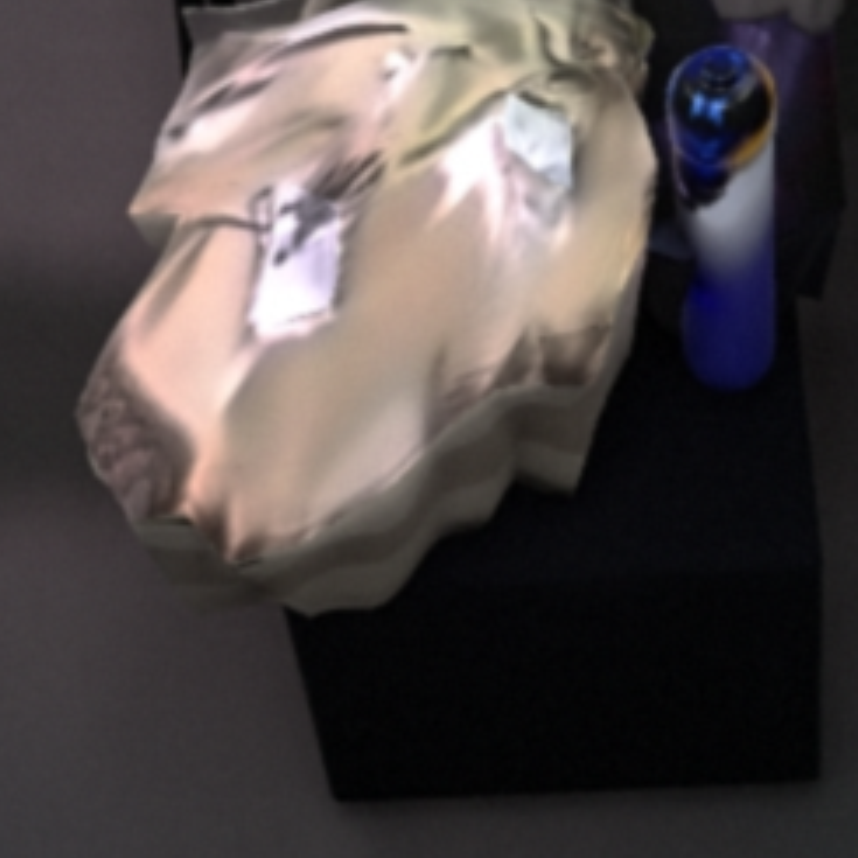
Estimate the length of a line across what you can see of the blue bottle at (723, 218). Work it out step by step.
Real span ~ 6.8 cm
Edge pixels: (675, 218), (773, 218)
Span in pixels = 773 - 675 = 98 px
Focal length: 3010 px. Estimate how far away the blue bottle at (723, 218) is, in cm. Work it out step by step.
Distance from the camera = focal length * real span / span in pixels = 3010 * 6.8 / 98 = 208.9 cm
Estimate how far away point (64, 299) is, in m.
2.85
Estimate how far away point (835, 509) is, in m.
2.59
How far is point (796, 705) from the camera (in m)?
2.33
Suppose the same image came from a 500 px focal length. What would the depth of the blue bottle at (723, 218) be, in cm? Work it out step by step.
Distance from the camera = focal length * real span / span in pixels = 500 * 6.8 / 98 = 34.7 cm
